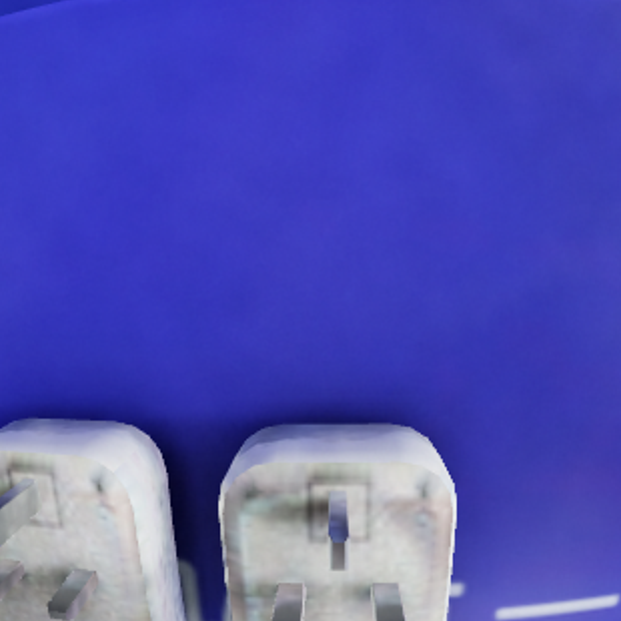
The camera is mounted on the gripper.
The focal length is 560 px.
deeper object, the white electrical adapter at (61, 521) vs the surface at (145, 93): surface at (145, 93)
lens-to-surface at (115, 553) distance (cm): 12.2
distance the surface at (115, 553) to the white electrical adapter at (61, 521) (cm): 1.6
the surface at (123, 107) camera distance (cm): 14.4
